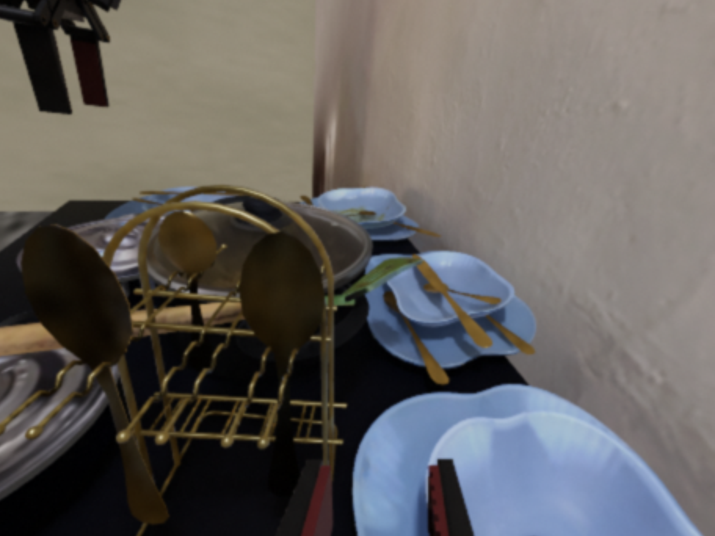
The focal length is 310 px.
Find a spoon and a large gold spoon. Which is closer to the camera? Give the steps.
Spoon: pixel (181, 232), depth ≈ 18.2 cm
Large gold spoon: pixel (102, 329), depth ≈ 12.7 cm
Comparison: 12.7 < 18.2
Closer: large gold spoon
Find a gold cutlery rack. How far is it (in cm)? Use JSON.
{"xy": [171, 434], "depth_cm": 18.5}
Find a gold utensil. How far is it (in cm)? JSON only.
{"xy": [438, 378], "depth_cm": 31.7}
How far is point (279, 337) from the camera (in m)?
0.150
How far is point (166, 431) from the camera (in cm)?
10.7
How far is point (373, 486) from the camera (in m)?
0.230
